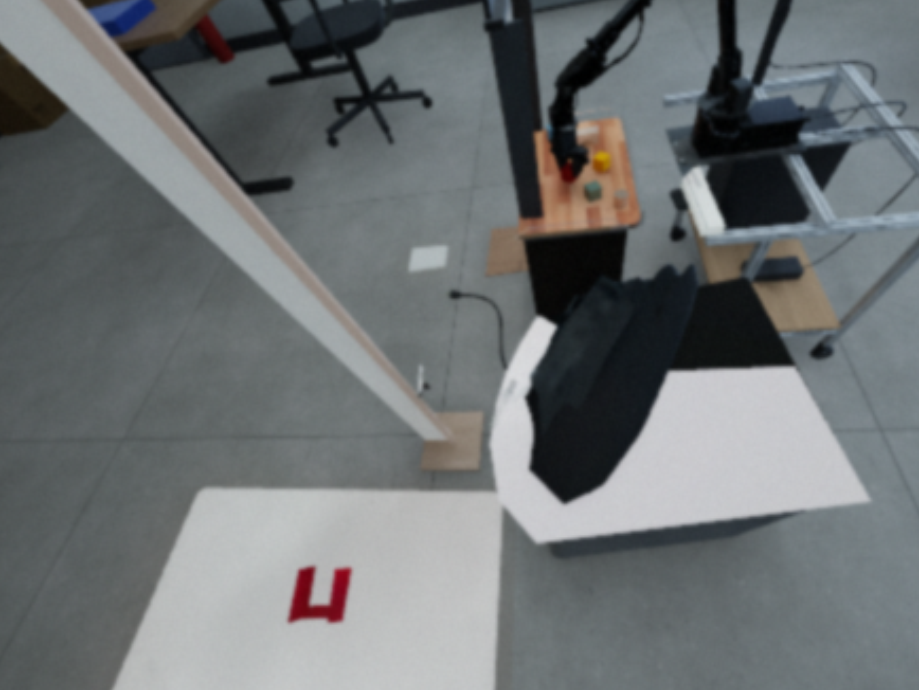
the black crumpled fabric at pixel [608, 352] span across: 7.9 in.
